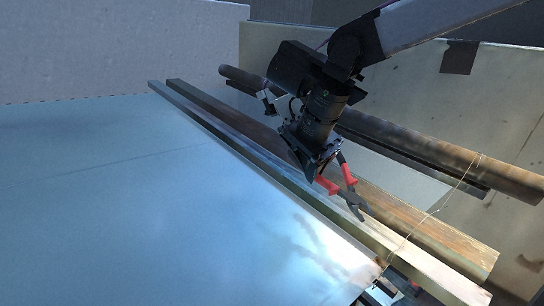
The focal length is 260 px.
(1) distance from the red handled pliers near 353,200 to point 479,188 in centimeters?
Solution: They're about 48.6 centimeters apart.
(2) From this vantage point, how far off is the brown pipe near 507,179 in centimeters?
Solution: 66.1 centimeters.
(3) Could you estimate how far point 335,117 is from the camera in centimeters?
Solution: The depth is 39.2 centimeters.
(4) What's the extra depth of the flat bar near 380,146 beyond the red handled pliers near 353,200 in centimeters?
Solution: Close to 43.5 centimeters.
